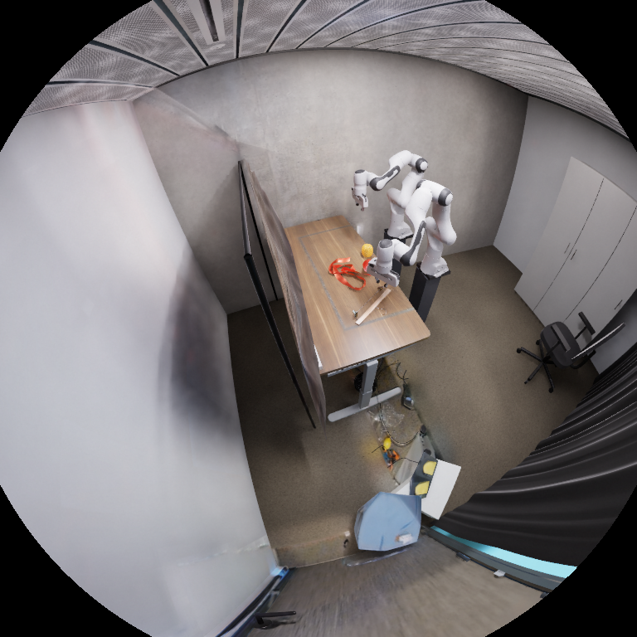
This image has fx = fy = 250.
Assess if the white rectangular slab @ (441, 475) is at a larger distance from the camera than the blue bin @ (381, 521). -> yes
So how far away from us is the spot at pixel (181, 421) in this picture? Use a full sentence. -> The distance between the lens and the spot at pixel (181, 421) is 1.063 metres.
Which lies at the greater depth: the spot at pixel (249, 80) or the spot at pixel (318, 138)? Use a full sentence. -> Of the spot at pixel (249, 80) and the spot at pixel (318, 138), the one farther from the camera is the spot at pixel (318, 138).
What is the depth value of the spot at pixel (375, 352)? Use a full sentence. -> In this image, the depth of the spot at pixel (375, 352) is roughly 1.303 metres.
How far does the spot at pixel (125, 364) lie from the point of view of this shot? Use a full sentence. -> Relative to the camera, the spot at pixel (125, 364) sits at a depth of 0.779 metres.
depth from camera for the spot at pixel (152, 285)
Use a full sentence. -> In this image, the depth of the spot at pixel (152, 285) is roughly 1.173 metres.
Depth reading at the spot at pixel (534, 374)? Use a full sentence. -> Measured from the camera, the spot at pixel (534, 374) is 1.753 metres away.
